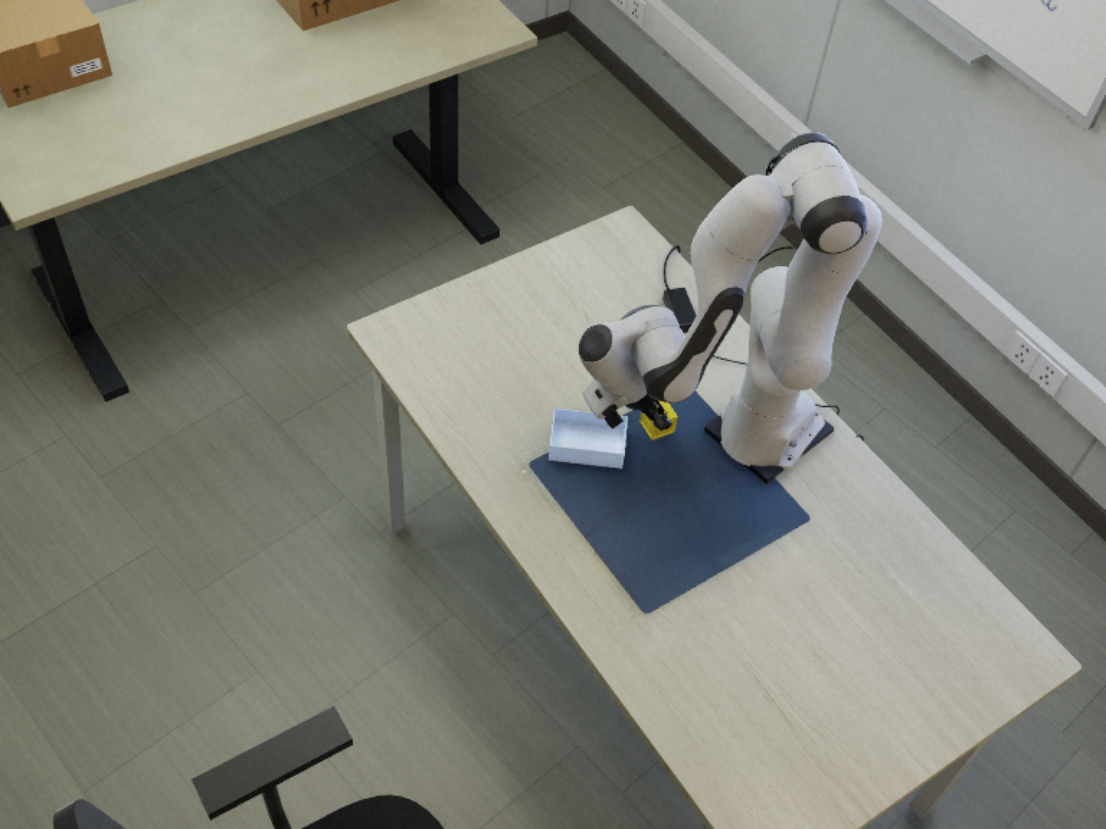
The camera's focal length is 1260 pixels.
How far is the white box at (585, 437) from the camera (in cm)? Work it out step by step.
Real span ≈ 14.7 cm
Edges: (551, 434), (624, 442)
Span in pixels = √((624 - 551)² + (442 - 434)²) = 73 px
Distance from the camera = focal length · real span / span in pixels = 1260 · 14.7 / 73 = 253.7 cm
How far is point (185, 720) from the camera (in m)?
2.876
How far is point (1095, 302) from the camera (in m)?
3.043
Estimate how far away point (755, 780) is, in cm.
209.5
